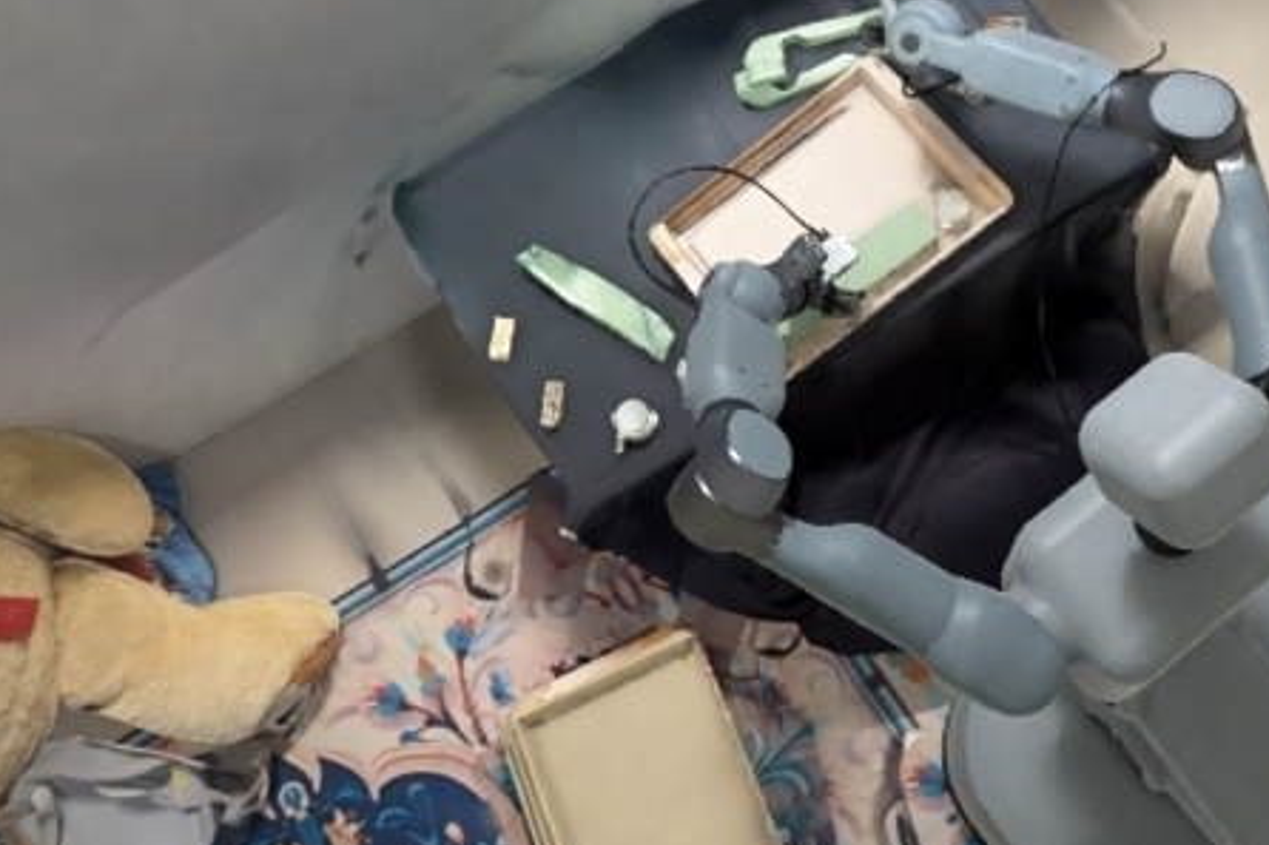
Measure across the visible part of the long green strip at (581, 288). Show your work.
True span ≈ 23.4 cm
Edges: (526, 253), (670, 345)
Span in pixels = √((670 - 526)² + (345 - 253)²) = 171 px
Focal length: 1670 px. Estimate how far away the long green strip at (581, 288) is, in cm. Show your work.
Depth = focal length × true span / span in pixels = 1670 × 23.4 / 171 = 228.5 cm
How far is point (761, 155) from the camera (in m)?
2.31
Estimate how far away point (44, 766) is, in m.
2.25
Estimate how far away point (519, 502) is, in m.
2.55
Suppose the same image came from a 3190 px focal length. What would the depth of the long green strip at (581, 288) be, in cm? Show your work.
Depth = focal length × true span / span in pixels = 3190 × 23.4 / 171 = 436.5 cm
